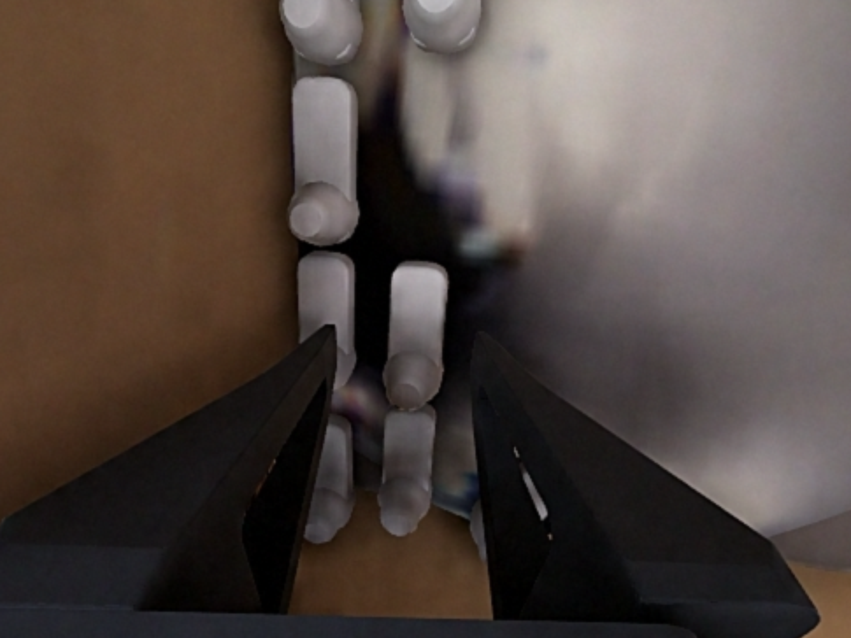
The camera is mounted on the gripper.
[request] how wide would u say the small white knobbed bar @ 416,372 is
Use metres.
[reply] Best guess: 0.017 metres.
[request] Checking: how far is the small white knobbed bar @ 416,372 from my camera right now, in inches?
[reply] The small white knobbed bar @ 416,372 sits about 4.9 inches away.
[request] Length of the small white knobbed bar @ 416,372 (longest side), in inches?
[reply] Best guess, 1.8 inches.
